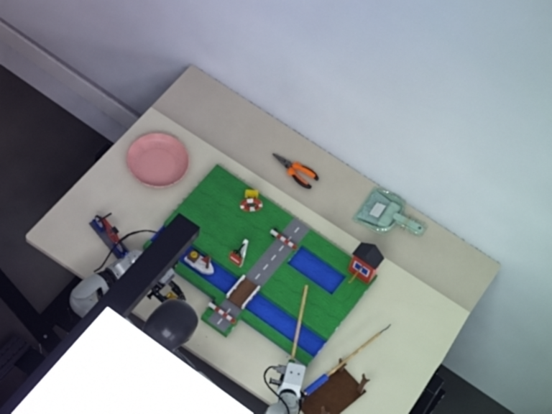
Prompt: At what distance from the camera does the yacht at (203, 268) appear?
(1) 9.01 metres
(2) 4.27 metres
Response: (2) 4.27 metres

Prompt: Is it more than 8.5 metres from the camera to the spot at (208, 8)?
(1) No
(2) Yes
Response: (1) No

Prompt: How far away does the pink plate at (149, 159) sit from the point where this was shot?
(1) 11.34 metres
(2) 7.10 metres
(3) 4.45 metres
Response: (3) 4.45 metres

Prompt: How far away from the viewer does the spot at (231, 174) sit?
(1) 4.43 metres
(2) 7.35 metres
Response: (1) 4.43 metres

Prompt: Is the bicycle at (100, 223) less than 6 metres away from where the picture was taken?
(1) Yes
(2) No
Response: (1) Yes

